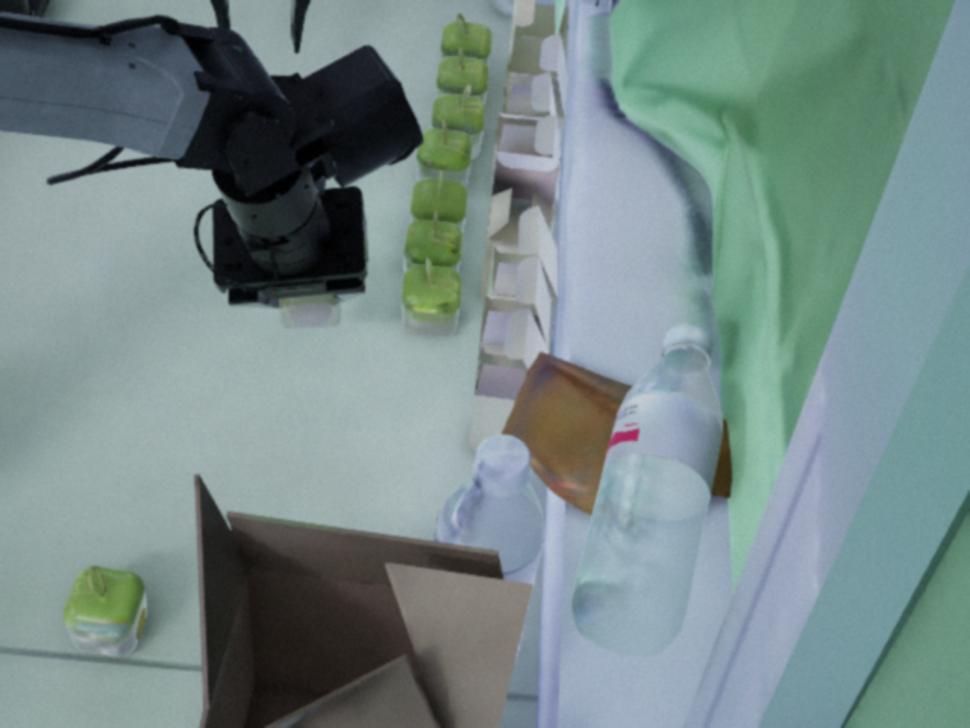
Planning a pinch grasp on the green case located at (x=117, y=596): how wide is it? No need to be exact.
The green case located at (x=117, y=596) measures 5 centimetres across.
